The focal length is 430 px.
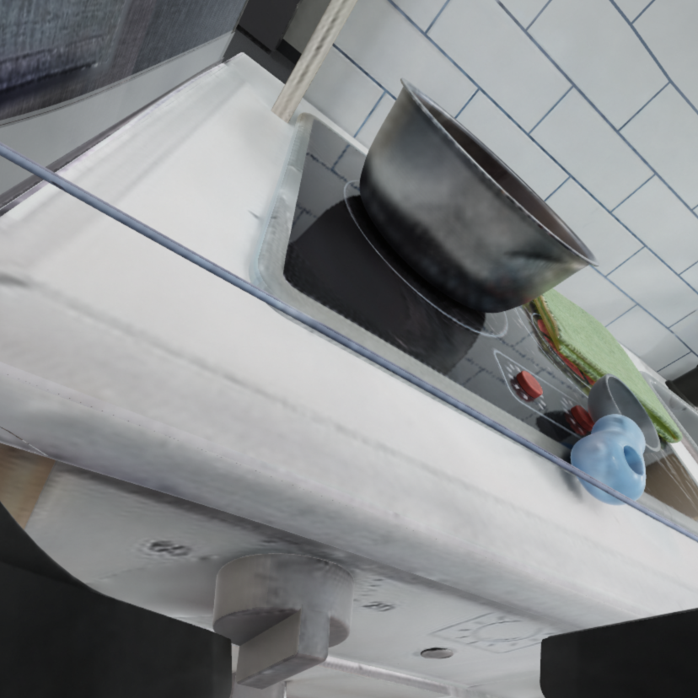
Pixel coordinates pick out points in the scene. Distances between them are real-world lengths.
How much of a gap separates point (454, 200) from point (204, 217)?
0.285ft

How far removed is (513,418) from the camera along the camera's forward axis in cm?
15.3

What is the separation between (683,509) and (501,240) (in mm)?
159

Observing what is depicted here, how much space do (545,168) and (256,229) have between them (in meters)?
0.272

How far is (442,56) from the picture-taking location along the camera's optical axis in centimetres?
27.1

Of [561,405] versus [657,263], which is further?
[657,263]

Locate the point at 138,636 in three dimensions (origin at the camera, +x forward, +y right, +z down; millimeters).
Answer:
(53, -26, 35)

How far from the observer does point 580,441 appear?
0.154 m

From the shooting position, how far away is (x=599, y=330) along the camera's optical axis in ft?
1.046

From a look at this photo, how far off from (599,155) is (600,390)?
214mm

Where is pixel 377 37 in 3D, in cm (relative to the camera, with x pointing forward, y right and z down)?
(26.3, 1.7, -19.5)

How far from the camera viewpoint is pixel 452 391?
0.451ft

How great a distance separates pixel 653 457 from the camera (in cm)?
23.2

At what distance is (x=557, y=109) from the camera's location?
11.54 inches

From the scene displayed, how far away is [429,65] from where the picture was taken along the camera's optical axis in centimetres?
27.4

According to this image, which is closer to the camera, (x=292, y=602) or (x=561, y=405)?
(x=292, y=602)

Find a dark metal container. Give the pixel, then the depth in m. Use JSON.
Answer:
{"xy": [463, 193], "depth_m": 0.150}

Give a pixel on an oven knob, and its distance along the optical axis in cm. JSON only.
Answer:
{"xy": [279, 607], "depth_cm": 11.1}

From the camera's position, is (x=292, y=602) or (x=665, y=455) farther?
(x=665, y=455)
